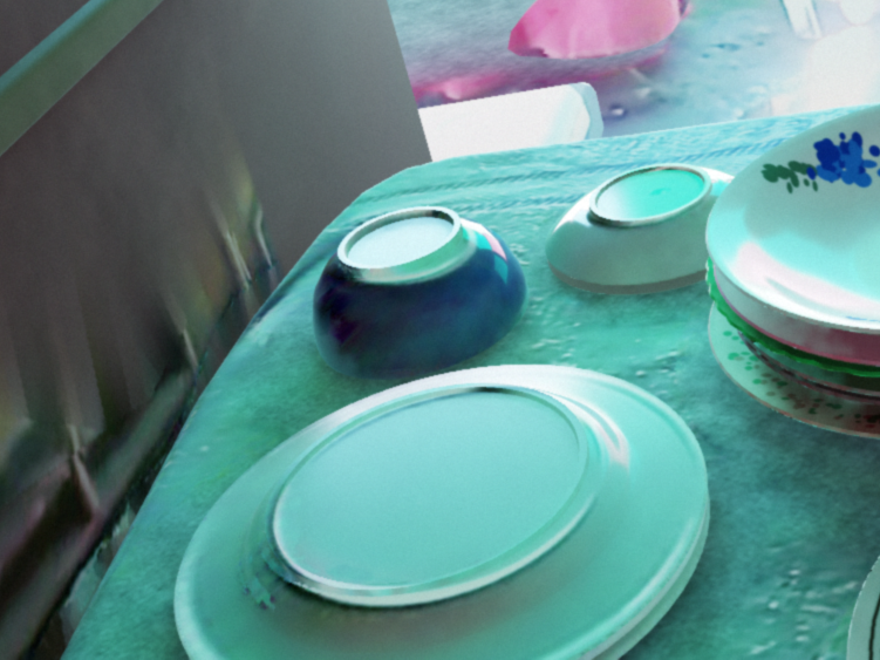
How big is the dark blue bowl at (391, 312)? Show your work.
True span ~ 12.2 cm
Opposite edges: (313, 325), (515, 257)
Span in pixels = sqrt((515 - 313)**2 + (325 - 257)**2) = 213 px
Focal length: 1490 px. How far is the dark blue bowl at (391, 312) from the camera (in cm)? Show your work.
Distance from the camera = focal length * true span / span in pixels = 1490 * 12.2 / 213 = 85.3 cm
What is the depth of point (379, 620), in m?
0.600
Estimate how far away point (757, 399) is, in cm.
68.2
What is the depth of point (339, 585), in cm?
61.3
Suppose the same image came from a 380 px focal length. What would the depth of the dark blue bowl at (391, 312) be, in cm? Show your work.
Distance from the camera = focal length * true span / span in pixels = 380 * 12.2 / 213 = 21.8 cm
